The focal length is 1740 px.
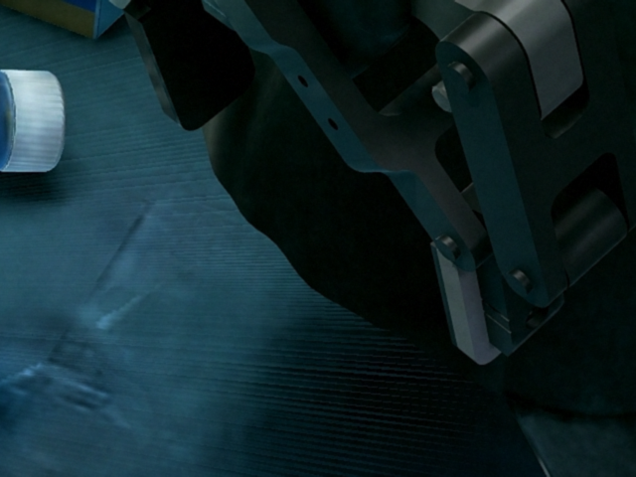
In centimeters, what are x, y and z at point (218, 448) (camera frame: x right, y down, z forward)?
(-2.8, 5.9, 48.5)

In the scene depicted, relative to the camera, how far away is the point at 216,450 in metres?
0.485

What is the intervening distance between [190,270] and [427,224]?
24.6cm

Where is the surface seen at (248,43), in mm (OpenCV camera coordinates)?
(-12, -33, 292)

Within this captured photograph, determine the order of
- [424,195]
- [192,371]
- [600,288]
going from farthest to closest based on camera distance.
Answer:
[192,371], [600,288], [424,195]

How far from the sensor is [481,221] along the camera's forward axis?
0.979ft

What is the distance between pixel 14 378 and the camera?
1.616ft

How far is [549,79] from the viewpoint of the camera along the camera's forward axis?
257 millimetres

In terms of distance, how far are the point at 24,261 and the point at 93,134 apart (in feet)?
0.237

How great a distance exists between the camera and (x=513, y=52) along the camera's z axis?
250 mm

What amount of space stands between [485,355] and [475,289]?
0.072ft

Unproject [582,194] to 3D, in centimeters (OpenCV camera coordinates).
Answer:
(4.4, -0.7, 28.9)

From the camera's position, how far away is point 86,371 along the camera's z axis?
19.68 inches

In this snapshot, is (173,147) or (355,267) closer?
(355,267)

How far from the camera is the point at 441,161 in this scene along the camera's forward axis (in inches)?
13.68

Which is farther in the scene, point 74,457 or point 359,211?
point 74,457

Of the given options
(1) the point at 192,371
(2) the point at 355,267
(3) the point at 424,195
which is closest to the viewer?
(3) the point at 424,195

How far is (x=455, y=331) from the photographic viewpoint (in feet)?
1.093

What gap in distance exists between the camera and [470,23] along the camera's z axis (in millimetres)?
252

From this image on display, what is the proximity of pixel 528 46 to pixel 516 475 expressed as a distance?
26.7cm

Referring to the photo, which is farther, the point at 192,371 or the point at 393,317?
the point at 192,371

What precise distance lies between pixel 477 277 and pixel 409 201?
23mm

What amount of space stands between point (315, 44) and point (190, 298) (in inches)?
10.04
